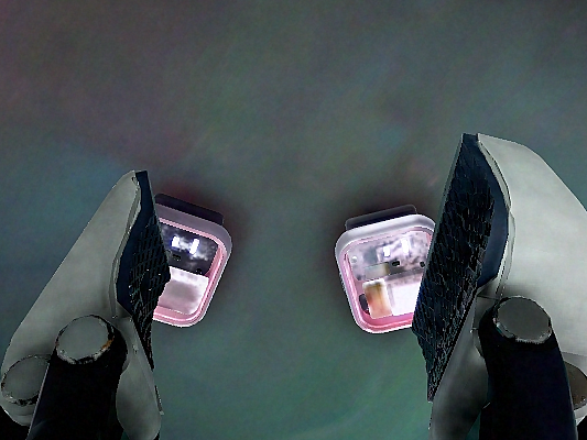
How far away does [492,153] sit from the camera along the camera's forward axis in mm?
93

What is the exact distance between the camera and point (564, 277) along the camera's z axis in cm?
8.3

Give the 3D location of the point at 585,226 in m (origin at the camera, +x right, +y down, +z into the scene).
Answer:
(0.043, 0.001, 0.084)

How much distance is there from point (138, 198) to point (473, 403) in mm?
70

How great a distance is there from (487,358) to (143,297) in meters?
0.065

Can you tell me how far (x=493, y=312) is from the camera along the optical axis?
7.9cm

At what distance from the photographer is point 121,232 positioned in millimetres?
106

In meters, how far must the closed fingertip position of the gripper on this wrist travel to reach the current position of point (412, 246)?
0.091

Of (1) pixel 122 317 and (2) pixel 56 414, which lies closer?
(2) pixel 56 414

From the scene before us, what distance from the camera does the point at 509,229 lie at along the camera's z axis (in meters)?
0.084

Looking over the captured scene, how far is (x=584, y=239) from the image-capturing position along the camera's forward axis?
83 millimetres

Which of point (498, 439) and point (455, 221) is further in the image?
point (455, 221)

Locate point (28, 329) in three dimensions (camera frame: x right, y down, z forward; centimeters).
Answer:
(-4.3, 1.8, 9.4)

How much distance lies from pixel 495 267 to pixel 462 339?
1.5 centimetres

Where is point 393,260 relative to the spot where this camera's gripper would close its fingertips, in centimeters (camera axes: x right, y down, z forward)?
(3.6, 2.5, 8.1)

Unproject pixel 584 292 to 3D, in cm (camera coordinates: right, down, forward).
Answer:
(4.2, 1.1, 8.3)

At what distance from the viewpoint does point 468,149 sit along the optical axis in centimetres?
9.4

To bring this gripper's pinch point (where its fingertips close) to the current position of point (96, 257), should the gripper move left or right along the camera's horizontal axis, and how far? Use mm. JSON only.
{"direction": "left", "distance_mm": 36}

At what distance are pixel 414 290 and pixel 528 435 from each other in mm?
151

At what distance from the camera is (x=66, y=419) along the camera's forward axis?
0.071 meters

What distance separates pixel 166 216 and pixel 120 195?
86 millimetres

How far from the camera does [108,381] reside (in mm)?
80

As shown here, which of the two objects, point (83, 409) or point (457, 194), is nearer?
point (83, 409)

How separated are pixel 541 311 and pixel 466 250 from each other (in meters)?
0.025

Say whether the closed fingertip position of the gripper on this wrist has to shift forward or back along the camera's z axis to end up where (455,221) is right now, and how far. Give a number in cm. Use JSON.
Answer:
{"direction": "back", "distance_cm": 2.6}
